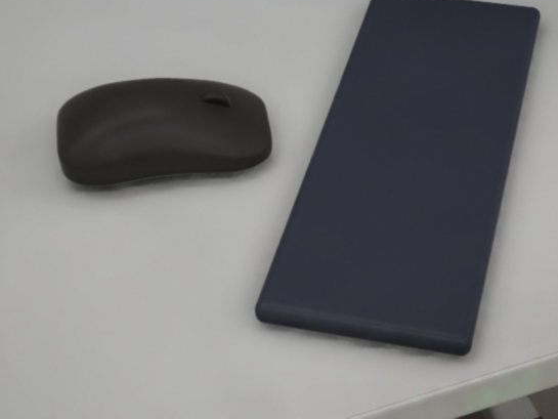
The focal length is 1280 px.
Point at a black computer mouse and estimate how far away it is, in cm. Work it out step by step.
Pixel: (170, 132)
Edge pixels: (56, 139), (268, 116)
Size in the image = sqrt((268 - 56)^2 + (139 - 116)^2) = 213 px
Real size: about 10.9 cm
Depth = focal length * real size / size in the image = 1280 * 10.9 / 213 = 65.5 cm
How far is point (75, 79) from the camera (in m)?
0.726
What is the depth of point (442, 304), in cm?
57.8
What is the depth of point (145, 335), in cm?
58.6
